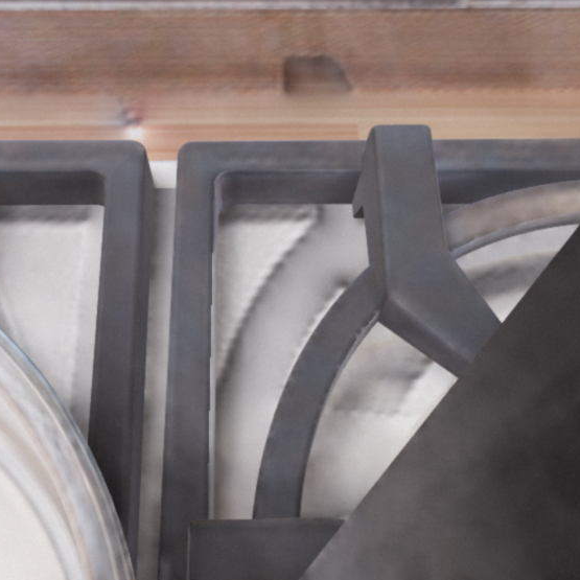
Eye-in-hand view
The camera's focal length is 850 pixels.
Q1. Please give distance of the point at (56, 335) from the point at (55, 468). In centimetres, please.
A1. 5.9

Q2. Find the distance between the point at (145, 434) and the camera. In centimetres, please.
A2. 12.8

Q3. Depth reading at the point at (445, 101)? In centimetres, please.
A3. 17.4

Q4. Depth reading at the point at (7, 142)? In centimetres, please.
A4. 13.8

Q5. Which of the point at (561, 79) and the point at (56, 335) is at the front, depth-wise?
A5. point at (56, 335)

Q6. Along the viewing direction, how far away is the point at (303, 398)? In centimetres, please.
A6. 11.8

